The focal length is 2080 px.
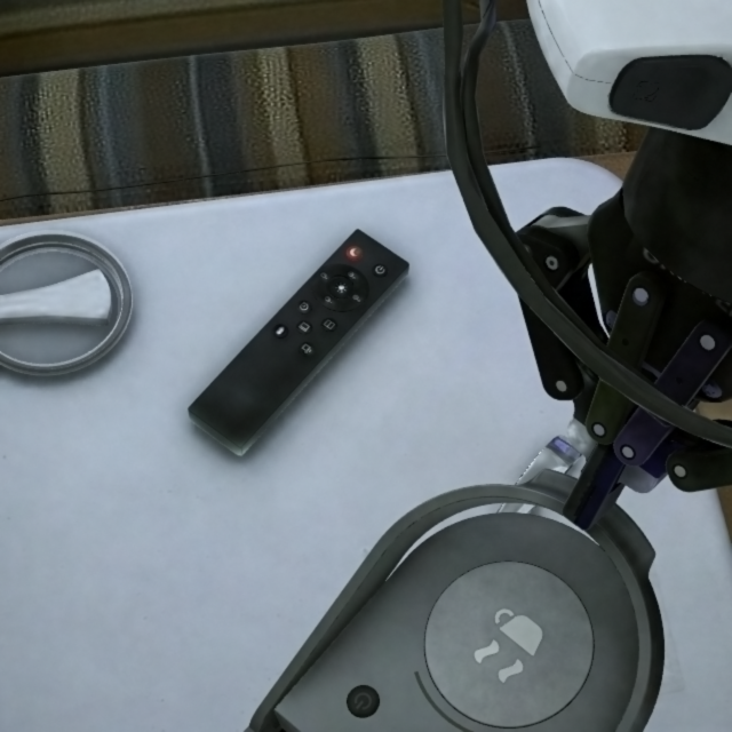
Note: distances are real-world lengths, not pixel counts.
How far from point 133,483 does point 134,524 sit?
0.96 inches

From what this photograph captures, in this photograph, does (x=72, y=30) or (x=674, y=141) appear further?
(x=72, y=30)

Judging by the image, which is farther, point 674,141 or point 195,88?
point 195,88

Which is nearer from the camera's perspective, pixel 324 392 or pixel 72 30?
pixel 324 392

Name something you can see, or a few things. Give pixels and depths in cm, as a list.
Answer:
- black remote control (245,379): 113.7 cm

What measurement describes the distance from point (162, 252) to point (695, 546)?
0.345 meters

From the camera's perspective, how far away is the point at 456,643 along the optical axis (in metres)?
0.747

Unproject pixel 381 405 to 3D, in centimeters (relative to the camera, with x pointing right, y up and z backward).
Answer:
(0.9, -2.2, -114.8)

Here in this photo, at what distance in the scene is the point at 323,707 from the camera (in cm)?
74.2

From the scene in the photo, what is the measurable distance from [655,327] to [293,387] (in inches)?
19.72

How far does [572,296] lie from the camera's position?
68.7 cm

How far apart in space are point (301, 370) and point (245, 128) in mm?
226

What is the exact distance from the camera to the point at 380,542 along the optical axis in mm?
739

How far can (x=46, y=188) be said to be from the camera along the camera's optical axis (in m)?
1.280

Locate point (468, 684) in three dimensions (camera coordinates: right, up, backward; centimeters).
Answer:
(3.6, -11.4, -74.1)

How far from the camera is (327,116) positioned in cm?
131.0

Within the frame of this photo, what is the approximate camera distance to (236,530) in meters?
1.110

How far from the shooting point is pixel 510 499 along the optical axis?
0.733 m
